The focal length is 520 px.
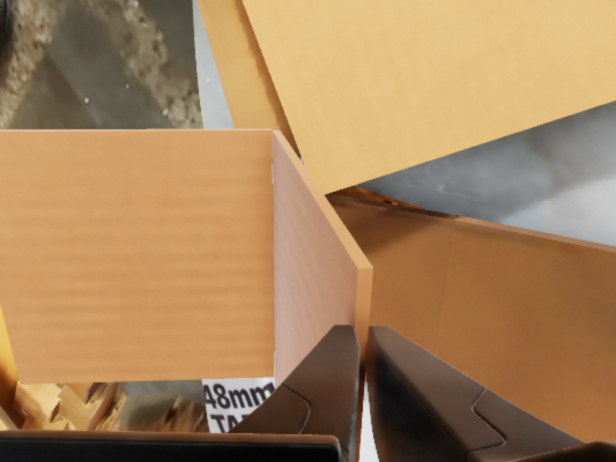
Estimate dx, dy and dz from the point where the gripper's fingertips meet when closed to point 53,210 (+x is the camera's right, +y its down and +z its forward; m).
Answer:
(-0.115, -0.033, 0.105)

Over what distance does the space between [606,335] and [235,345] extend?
0.193 metres

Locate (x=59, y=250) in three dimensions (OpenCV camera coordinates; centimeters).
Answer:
(-10.6, 0.8, 22.1)

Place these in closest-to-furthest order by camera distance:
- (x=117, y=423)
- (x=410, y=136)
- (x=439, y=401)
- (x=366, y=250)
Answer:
(x=439, y=401)
(x=410, y=136)
(x=366, y=250)
(x=117, y=423)

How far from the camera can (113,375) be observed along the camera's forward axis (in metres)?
0.248

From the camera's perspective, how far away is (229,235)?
0.736 feet

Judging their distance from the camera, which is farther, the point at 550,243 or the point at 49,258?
the point at 550,243

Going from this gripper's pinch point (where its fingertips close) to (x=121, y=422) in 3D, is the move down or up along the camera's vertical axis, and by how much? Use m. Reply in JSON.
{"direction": "down", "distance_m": 0.169}

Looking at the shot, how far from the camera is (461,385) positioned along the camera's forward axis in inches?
2.95

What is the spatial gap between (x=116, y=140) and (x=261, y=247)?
74mm

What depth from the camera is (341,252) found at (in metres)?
0.111

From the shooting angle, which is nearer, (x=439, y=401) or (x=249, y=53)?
(x=439, y=401)

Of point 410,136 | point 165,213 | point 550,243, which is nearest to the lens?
point 165,213

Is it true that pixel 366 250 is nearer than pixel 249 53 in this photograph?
No

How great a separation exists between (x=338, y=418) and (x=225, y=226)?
16.5cm

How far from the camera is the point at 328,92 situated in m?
0.254

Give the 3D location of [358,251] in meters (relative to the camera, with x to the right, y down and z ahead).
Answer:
(0.010, 0.004, 0.106)

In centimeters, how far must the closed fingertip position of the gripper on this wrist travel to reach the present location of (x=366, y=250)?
22.1

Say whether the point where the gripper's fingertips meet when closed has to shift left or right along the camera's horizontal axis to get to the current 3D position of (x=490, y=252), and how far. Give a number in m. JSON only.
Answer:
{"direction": "right", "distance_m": 0.091}

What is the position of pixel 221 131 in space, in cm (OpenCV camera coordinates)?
(-3.4, -3.9, 20.7)

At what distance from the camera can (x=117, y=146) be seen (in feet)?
0.675

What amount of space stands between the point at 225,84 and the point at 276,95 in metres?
0.028

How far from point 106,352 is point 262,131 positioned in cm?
12.8

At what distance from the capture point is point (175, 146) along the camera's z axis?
0.207 metres

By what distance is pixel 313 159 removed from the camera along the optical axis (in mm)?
266

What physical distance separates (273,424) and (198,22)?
341 mm

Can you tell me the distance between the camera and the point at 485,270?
29.7 centimetres
